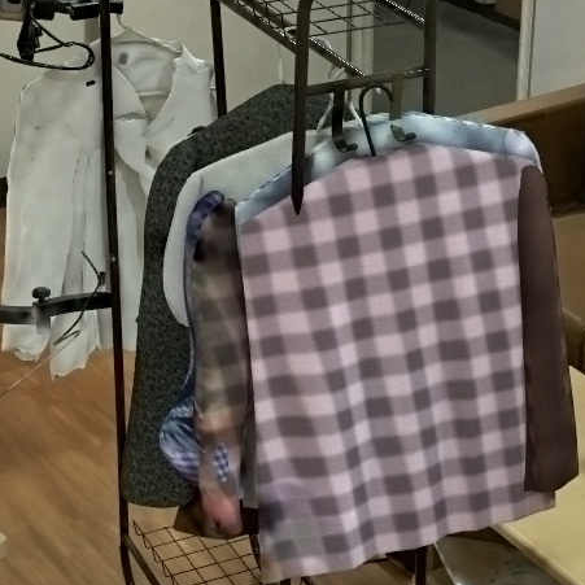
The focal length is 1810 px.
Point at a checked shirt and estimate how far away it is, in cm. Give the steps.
Position in the image: (404, 250)
Opposite edges: (196, 347), (561, 306)
Apparent size = sqrt((561 - 196)^2 + (347 - 306)^2) = 367 px
Real size ≈ 57.1 cm
Depth = focal length * real size / apparent size = 1810 * 57.1 / 367 = 281.6 cm
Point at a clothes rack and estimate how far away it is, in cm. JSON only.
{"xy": [428, 82], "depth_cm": 268.2}
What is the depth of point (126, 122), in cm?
346.2
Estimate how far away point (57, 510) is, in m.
4.246
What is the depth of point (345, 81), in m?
2.624
